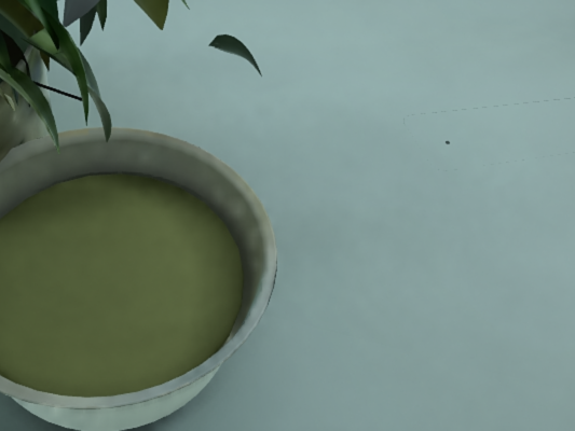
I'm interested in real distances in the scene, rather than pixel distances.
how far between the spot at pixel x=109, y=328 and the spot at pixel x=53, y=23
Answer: About 14.4 cm
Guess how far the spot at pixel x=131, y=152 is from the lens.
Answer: About 34.3 cm
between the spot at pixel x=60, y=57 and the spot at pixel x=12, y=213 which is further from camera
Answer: The spot at pixel x=12, y=213
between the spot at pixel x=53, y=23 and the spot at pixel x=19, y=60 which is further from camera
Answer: The spot at pixel x=19, y=60
